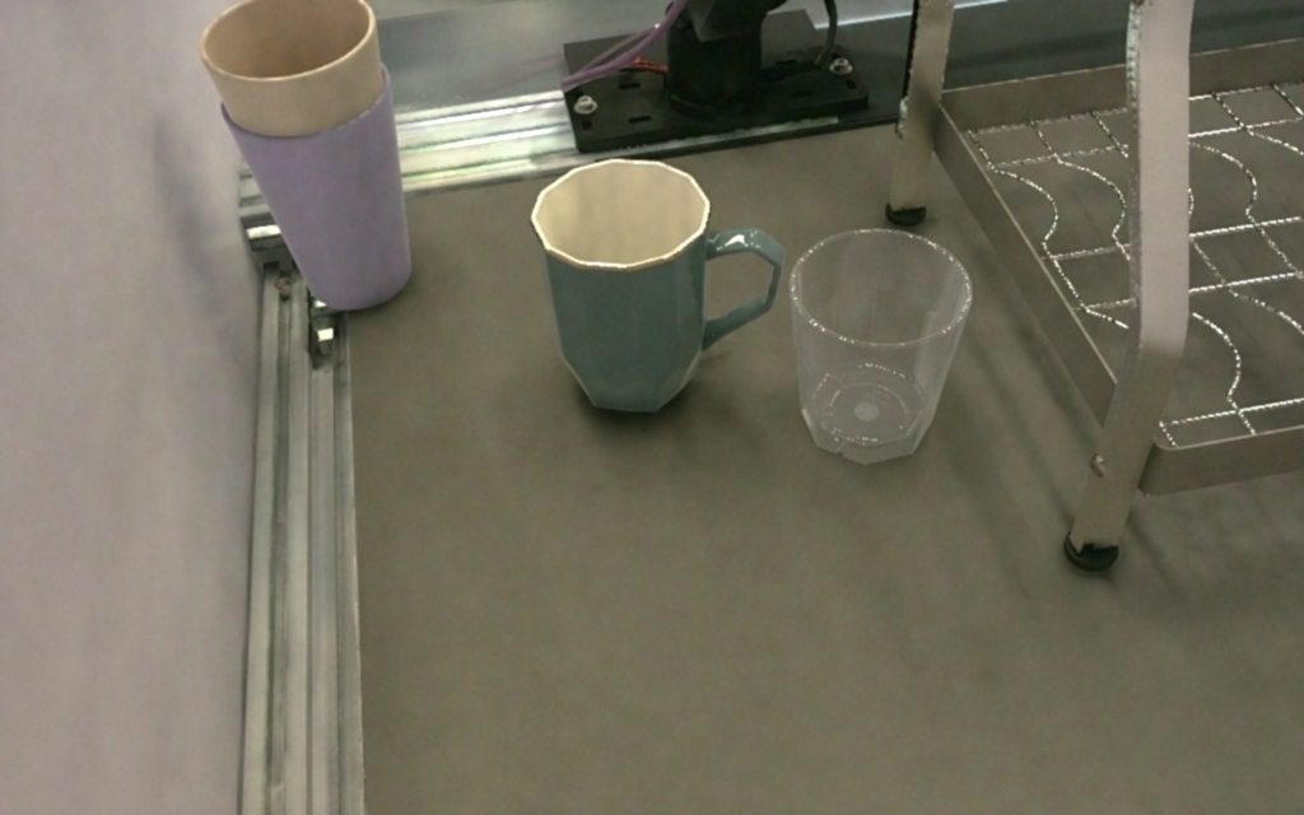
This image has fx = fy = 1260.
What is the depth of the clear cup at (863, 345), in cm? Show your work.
Actual size ≈ 11.4 cm
Endpoints: (832, 452), (898, 230)
Apparent size = √((898 - 832)² + (452 - 230)²) = 232 px
Depth = focal length · actual size / apparent size = 1260 · 11.4 / 232 = 61.9 cm
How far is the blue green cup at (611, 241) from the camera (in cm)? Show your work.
Actual size ≈ 11.4 cm
Endpoints: (557, 180), (708, 348)
Apparent size = √((708 - 557)² + (348 - 180)²) = 226 px
Depth = focal length · actual size / apparent size = 1260 · 11.4 / 226 = 63.6 cm
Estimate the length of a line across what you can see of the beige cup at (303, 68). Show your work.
Actual size ≈ 8.4 cm
Endpoints: (205, 68), (380, 68)
Apparent size = 380 - 205 = 175 px
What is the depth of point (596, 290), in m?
0.586
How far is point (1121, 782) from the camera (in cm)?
51.1
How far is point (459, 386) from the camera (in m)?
0.685
